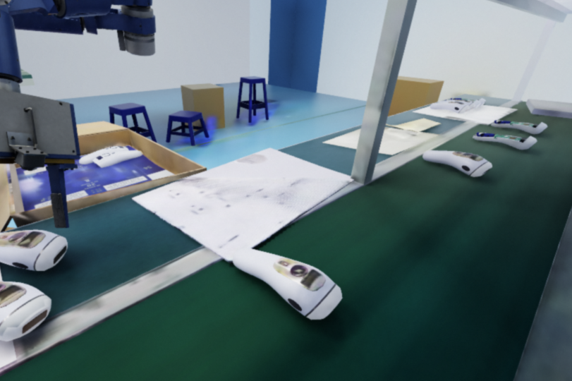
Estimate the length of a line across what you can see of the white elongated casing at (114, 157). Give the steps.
True size ≈ 16.8 cm
Edge pixels: (94, 163), (140, 151)
Apparent size = √((140 - 94)² + (163 - 151)²) = 48 px
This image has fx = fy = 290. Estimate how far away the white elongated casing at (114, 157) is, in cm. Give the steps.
Distance from the camera = focal length × true size / apparent size = 290 × 16.8 / 48 = 101.5 cm
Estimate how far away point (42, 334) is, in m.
0.376
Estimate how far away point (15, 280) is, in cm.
46.1
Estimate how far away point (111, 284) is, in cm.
45.7
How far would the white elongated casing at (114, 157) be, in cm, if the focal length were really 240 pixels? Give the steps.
Distance from the camera = focal length × true size / apparent size = 240 × 16.8 / 48 = 84.0 cm
